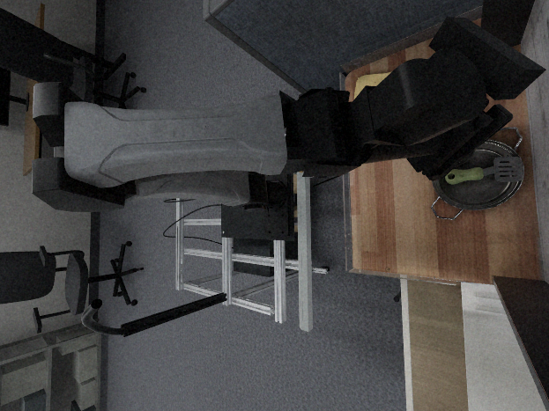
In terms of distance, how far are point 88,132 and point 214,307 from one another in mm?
1653

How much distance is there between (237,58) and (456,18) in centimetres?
162.5

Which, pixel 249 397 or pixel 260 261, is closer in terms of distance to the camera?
pixel 260 261

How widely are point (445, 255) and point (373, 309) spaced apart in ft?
2.430

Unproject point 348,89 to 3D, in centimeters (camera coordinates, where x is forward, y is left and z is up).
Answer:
(47.8, -14.7, 23.1)

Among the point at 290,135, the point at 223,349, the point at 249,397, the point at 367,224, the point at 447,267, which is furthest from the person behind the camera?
the point at 223,349

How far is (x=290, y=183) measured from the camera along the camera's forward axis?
56.0cm

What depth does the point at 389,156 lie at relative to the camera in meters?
0.257

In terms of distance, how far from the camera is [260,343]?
54.24 inches

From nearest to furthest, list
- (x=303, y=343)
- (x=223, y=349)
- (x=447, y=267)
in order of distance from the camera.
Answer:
(x=447, y=267)
(x=303, y=343)
(x=223, y=349)

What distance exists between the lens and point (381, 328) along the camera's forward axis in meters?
0.986

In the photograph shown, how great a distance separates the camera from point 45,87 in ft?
0.622

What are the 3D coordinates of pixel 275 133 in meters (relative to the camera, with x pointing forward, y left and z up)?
(0.212, -0.001, 0.064)

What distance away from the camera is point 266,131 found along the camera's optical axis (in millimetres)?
211

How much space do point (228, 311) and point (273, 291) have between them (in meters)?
0.419

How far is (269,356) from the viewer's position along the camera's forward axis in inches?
52.58

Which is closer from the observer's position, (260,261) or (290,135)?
(290,135)

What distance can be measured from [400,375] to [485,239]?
2.853 ft

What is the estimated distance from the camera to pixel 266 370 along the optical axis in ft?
4.409

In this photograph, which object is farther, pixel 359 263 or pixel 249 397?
pixel 249 397

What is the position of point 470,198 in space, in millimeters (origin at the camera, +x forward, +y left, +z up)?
(357, -288, 11)

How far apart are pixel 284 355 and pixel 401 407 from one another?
556 mm

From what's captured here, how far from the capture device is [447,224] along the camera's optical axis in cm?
37.4
